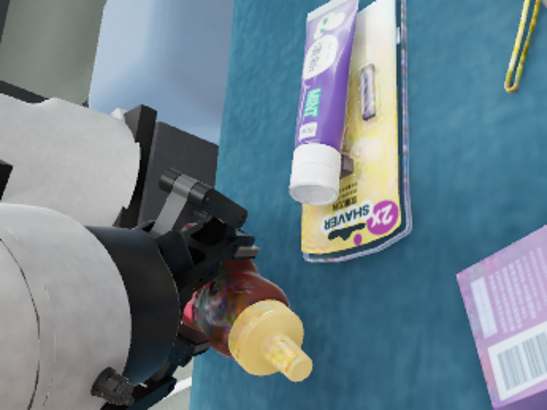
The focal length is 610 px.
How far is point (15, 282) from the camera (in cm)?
17.4
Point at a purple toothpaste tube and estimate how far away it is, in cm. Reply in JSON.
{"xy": [317, 144], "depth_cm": 40.6}
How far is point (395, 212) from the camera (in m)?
0.393
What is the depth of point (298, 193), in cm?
41.4
